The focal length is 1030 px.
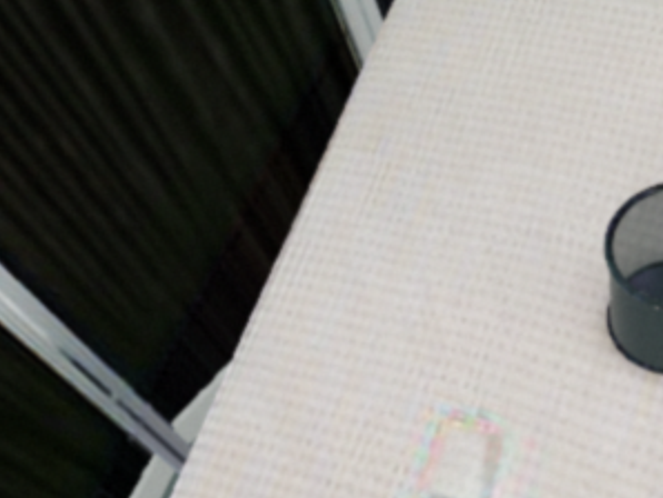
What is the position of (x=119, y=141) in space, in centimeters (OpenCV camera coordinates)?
(-22.9, -11.6, 110.6)

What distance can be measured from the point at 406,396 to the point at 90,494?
0.730m

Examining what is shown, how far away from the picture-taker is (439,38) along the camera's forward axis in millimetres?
871

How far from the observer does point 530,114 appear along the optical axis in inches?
31.54

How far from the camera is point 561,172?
0.765 metres

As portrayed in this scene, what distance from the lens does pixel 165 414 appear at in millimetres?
1406

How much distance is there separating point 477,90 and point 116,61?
1.337 feet

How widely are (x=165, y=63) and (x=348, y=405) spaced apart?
0.524 m

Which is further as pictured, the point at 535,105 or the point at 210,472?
the point at 535,105

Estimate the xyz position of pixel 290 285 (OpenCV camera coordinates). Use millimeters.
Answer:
(-31, 28, 782)

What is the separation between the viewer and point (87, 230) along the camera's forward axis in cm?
113.9

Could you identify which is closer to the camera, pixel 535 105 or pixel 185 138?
pixel 535 105

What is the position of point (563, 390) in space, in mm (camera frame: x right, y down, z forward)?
(153, 93, 675)

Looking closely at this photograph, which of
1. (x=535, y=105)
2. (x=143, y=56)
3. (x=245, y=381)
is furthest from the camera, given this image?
(x=143, y=56)

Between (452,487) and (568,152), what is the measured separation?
0.891 ft

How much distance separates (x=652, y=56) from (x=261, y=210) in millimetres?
639

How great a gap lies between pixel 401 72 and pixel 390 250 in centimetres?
17.5

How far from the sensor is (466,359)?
0.707m

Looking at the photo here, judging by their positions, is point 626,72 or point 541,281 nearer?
point 541,281

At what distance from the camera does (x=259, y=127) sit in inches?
49.21

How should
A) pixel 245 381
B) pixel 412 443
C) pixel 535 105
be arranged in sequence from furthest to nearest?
1. pixel 535 105
2. pixel 245 381
3. pixel 412 443

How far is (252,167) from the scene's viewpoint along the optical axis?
4.185 ft

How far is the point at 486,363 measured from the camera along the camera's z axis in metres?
0.701
